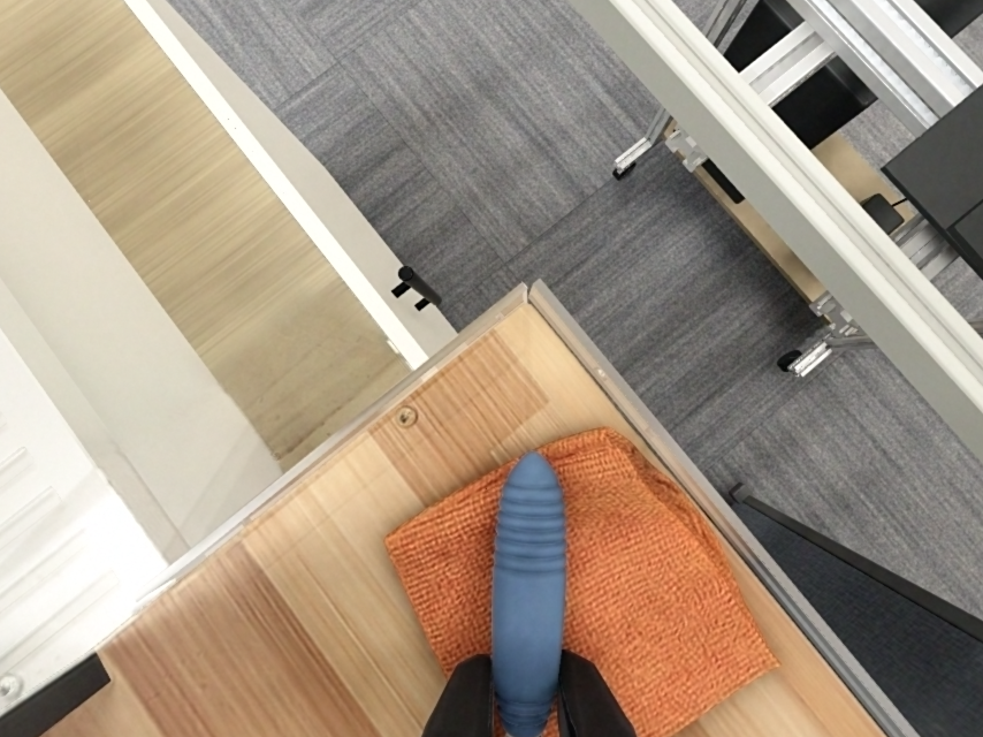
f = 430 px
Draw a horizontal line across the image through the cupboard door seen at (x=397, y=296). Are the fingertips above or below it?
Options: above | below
below
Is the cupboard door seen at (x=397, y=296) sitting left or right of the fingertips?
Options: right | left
left
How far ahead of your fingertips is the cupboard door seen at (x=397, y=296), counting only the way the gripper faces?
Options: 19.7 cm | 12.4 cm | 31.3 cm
19.7 cm
